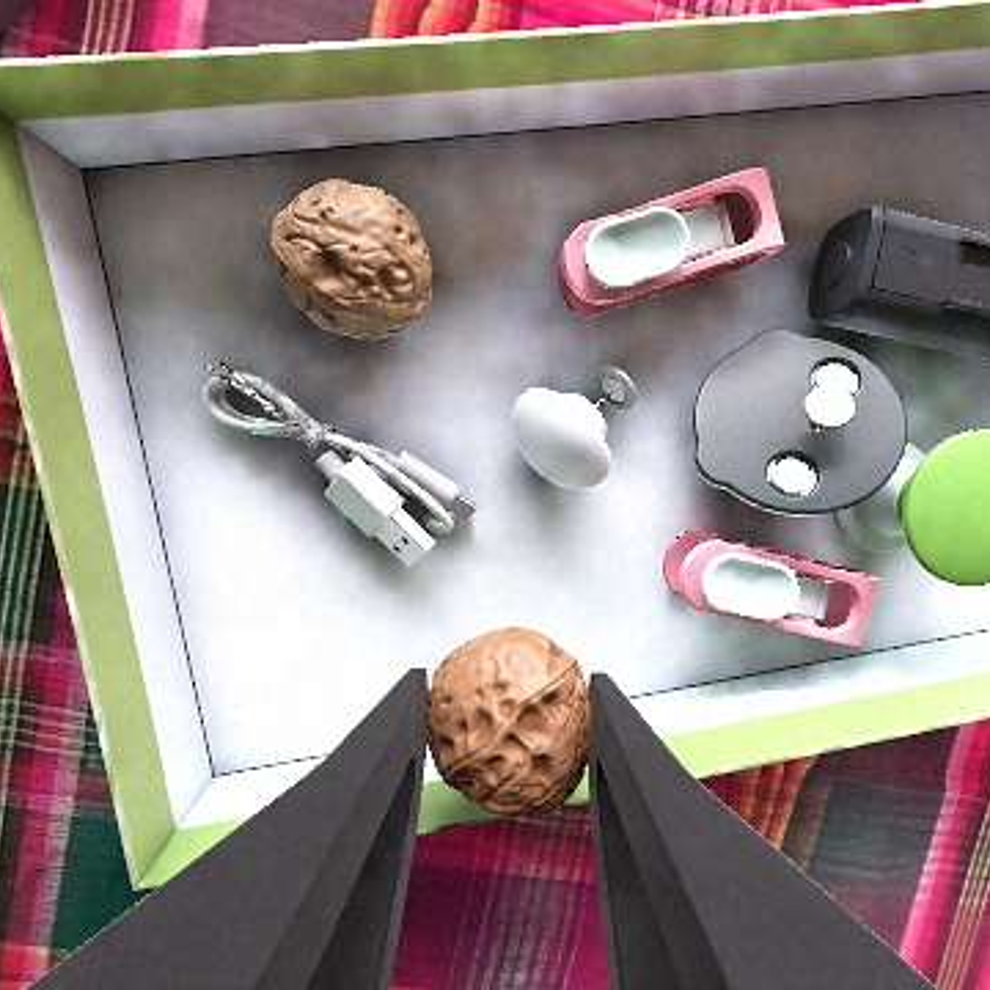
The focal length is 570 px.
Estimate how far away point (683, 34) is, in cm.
10.7
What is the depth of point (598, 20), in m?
0.139
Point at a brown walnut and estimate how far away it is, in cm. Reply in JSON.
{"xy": [512, 721], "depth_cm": 9.3}
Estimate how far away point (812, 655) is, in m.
0.161
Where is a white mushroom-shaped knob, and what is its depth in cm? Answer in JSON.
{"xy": [567, 424], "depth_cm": 12.0}
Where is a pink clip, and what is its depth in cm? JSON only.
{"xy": [636, 257], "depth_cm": 12.6}
